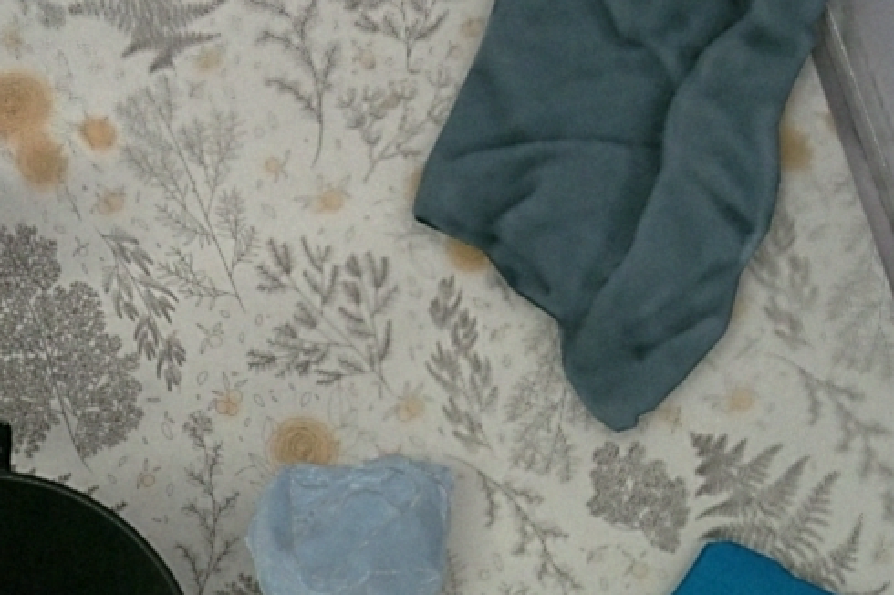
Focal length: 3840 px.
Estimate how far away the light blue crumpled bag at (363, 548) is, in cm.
228.1
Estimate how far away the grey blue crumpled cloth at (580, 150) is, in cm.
230.4
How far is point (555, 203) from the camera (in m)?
2.289
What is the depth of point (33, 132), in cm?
232.8
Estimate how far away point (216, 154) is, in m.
2.321
